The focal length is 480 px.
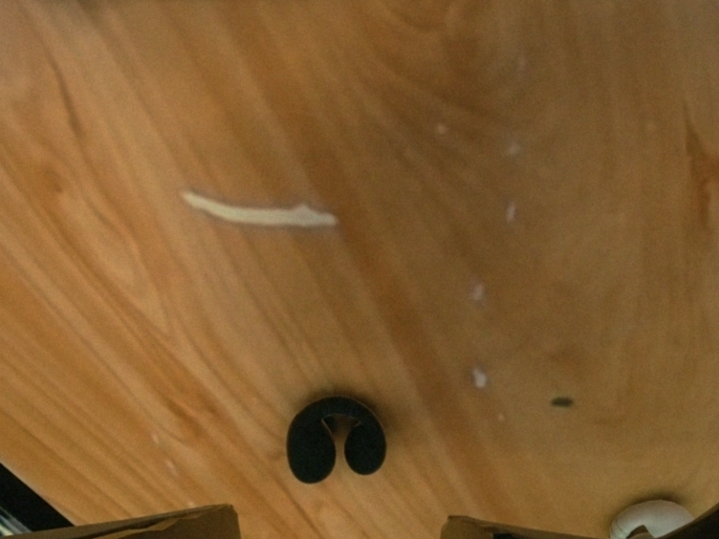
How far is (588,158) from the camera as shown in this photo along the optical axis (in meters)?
0.10

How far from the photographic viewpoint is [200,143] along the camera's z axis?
101 millimetres

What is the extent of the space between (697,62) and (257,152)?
0.295ft

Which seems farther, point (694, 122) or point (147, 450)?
point (147, 450)

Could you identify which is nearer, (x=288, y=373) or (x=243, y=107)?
(x=243, y=107)

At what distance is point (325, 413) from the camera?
0.12m

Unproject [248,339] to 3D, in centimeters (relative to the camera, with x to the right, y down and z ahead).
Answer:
(-2.9, 1.8, 12.3)

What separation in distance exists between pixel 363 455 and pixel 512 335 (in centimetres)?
5.0

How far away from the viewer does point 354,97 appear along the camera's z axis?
9.7 cm

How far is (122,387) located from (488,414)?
100mm

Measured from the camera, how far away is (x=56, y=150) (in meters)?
0.10

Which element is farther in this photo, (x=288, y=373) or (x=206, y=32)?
(x=288, y=373)

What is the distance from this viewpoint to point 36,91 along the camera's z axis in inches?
3.80

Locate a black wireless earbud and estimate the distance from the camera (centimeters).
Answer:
[306, 455], 12.1 centimeters

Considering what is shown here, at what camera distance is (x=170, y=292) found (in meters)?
0.12

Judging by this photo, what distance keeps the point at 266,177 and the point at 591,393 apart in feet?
0.34

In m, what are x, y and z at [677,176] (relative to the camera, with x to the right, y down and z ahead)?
(0.069, -0.020, 0.104)

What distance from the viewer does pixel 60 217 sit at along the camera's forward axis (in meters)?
0.11
